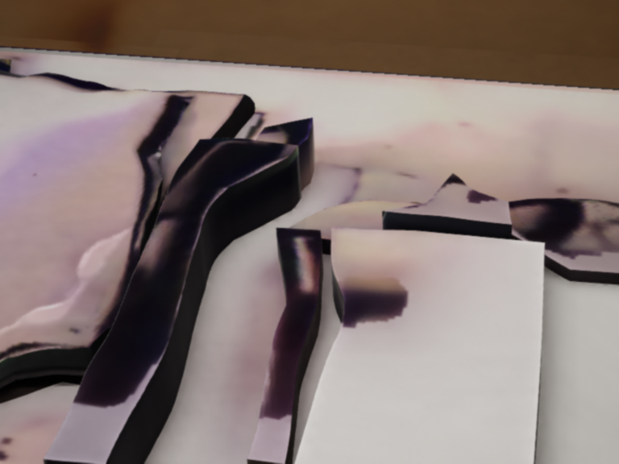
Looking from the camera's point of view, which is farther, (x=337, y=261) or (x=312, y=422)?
(x=337, y=261)

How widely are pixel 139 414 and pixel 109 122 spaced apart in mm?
591

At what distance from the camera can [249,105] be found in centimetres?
225.5

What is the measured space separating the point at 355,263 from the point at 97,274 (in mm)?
292

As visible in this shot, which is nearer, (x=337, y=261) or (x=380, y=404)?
(x=380, y=404)

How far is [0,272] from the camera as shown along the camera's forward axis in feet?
6.258

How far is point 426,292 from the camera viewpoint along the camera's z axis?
1.839 m

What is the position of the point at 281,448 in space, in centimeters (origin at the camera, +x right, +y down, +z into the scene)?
(-2.7, 21.4, 166.7)

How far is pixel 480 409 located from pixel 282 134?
0.552 metres

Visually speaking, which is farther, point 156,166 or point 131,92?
point 131,92

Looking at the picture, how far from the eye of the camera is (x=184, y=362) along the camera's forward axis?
1838 mm

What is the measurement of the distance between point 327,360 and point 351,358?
0.96 inches

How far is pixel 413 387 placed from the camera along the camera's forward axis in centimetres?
171.1

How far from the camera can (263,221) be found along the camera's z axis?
2049 millimetres

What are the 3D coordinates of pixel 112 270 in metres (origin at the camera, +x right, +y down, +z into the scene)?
(-0.224, 0.043, 1.915)

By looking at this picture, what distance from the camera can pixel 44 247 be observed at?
1943 mm

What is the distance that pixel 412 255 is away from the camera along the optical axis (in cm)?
189.7
